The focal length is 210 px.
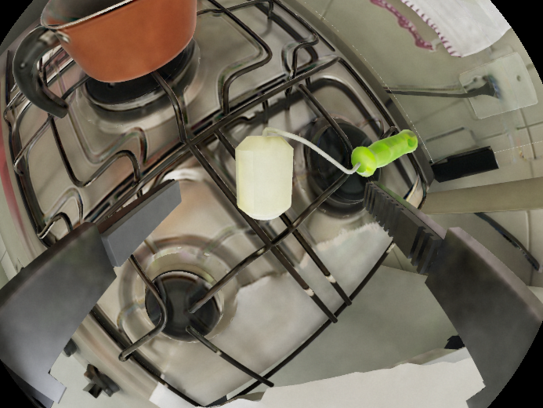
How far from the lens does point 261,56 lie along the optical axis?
0.731 ft

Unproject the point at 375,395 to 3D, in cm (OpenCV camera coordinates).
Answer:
(8.6, 15.2, 10.4)

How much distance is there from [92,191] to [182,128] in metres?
0.12

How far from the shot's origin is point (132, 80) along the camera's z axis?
0.516 ft

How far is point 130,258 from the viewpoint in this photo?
0.14 m

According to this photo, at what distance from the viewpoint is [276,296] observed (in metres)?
0.21

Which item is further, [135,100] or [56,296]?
[135,100]

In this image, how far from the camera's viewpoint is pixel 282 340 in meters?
0.20

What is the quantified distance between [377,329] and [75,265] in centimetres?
46.3

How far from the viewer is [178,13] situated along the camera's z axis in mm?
104

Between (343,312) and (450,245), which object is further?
(343,312)

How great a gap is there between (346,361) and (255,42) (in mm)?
554

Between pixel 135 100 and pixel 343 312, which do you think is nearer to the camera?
pixel 135 100

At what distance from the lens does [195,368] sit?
0.18 m

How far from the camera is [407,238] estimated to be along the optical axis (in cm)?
5.8

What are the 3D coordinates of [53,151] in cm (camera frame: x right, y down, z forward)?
(-25.8, -6.2, 14.7)

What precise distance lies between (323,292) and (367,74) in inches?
12.34

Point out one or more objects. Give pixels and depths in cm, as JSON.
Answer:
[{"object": "stove knob", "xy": [99, 376], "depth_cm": 14.3}, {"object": "small paint roller", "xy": [258, 176], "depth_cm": 11.8}, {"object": "stove grate", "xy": [266, 246], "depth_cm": 17.6}, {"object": "orange saucepan", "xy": [102, 29], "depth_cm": 7.0}]
